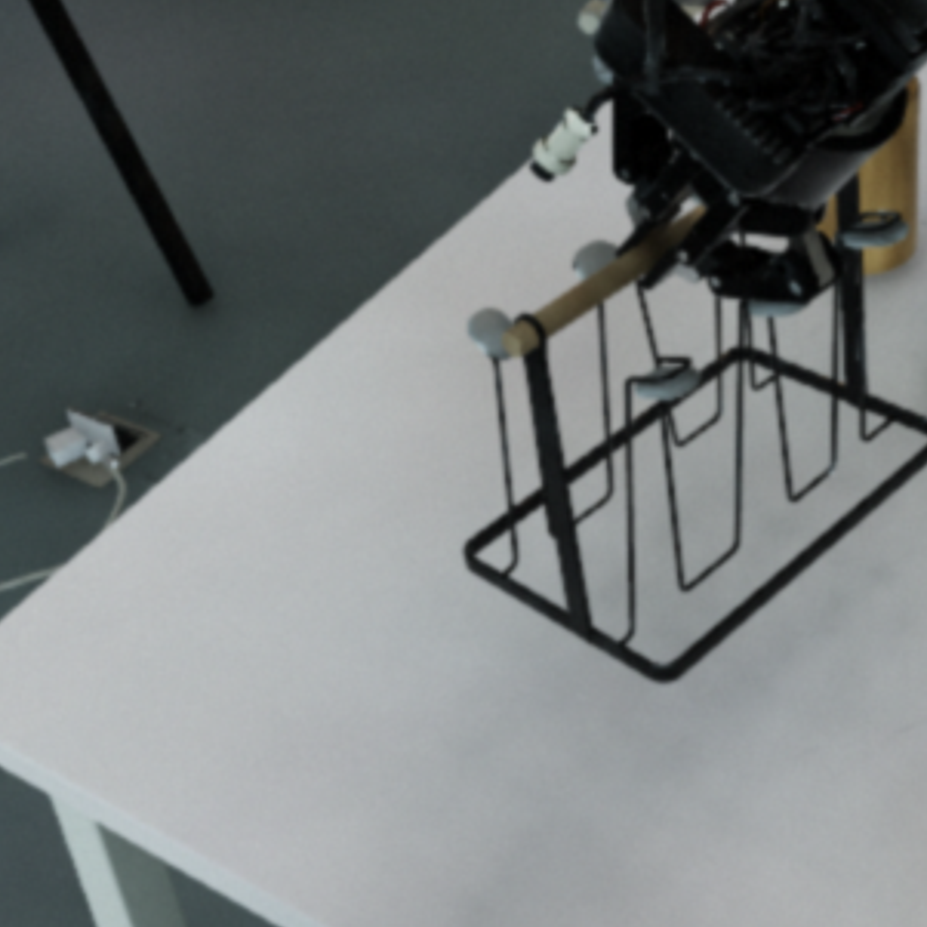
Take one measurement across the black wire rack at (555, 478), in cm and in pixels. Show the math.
Real size ≈ 27.9 cm
Edge pixels: (481, 578), (902, 215)
Size in pixels = sqrt((902 - 481)^2 + (578 - 215)^2) = 556 px
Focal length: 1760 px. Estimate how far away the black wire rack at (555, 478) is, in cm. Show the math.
Distance from the camera = focal length * real size / size in pixels = 1760 * 27.9 / 556 = 88.3 cm
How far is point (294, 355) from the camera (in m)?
2.50
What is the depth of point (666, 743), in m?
0.91
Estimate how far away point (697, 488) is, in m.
1.07
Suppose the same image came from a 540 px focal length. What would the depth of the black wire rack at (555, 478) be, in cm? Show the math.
Distance from the camera = focal length * real size / size in pixels = 540 * 27.9 / 556 = 27.1 cm
